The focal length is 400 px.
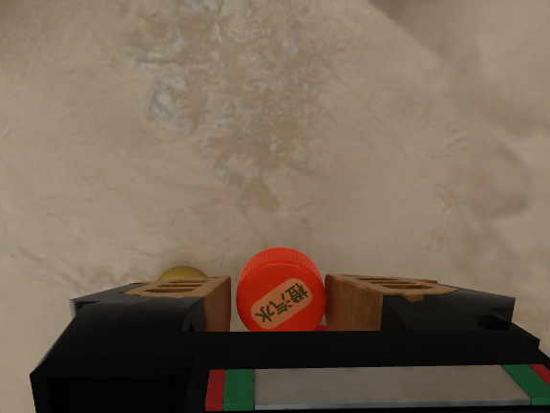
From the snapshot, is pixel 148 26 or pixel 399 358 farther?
pixel 148 26

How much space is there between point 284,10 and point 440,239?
4.74 inches

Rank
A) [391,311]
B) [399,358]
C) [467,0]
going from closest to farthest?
[399,358]
[391,311]
[467,0]

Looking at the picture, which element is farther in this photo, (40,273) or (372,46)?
(40,273)

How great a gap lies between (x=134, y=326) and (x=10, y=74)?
0.161 metres

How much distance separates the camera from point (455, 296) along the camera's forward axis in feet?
0.264

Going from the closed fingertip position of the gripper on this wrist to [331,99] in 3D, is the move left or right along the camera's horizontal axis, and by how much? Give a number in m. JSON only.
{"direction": "right", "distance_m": 0.022}

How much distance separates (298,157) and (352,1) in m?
0.064

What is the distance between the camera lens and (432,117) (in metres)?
0.172

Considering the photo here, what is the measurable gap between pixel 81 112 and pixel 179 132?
1.72 inches

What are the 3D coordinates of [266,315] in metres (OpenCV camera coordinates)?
(-0.003, 0.036, 0.134)

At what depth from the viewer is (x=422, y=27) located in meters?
0.161

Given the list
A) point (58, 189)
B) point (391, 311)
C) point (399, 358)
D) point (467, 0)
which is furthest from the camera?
point (58, 189)

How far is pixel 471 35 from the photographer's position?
0.162 m

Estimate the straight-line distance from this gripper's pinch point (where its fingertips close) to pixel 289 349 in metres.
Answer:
0.088

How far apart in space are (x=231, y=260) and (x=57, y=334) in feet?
0.336

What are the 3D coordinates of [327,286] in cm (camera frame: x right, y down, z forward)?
(1.8, 2.7, 13.8)

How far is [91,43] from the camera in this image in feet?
0.541

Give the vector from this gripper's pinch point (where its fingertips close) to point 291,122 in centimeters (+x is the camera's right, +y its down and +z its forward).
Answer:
(0.5, -6.6, 2.9)

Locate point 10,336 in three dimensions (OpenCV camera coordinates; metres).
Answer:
(-0.139, 0.068, 0.209)

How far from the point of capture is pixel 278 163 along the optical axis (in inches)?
7.03

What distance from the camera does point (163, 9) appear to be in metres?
0.161

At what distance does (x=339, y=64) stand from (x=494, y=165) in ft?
0.262

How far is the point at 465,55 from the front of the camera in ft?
0.539

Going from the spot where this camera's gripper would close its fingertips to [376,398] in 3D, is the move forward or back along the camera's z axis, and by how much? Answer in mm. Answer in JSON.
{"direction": "back", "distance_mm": 97}

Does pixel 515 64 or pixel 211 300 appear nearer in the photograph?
pixel 211 300

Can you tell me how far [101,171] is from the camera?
181 mm
